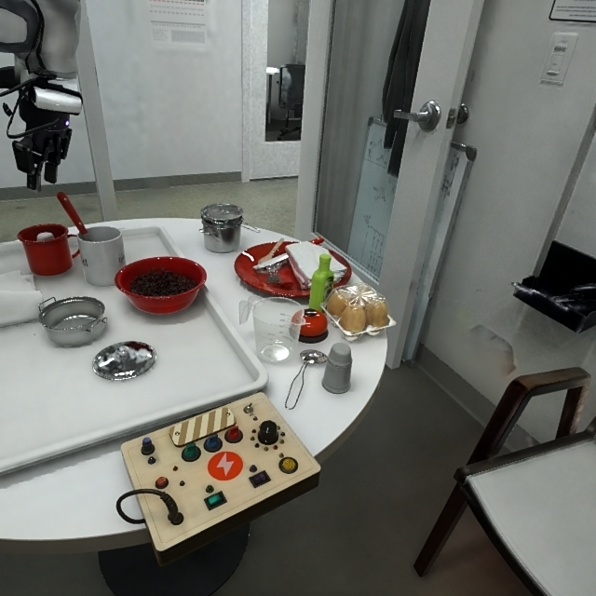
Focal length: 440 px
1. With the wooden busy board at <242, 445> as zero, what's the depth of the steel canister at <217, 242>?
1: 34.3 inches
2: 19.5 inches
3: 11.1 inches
2
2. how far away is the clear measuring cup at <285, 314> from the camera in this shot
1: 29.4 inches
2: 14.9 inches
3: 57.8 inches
1
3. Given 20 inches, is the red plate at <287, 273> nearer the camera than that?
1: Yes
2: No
2
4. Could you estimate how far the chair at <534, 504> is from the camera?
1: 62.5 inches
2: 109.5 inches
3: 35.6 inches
3
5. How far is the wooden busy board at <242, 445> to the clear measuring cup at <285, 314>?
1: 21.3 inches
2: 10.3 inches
2
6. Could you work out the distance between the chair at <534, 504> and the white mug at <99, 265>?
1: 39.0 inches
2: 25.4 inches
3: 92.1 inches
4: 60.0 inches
1
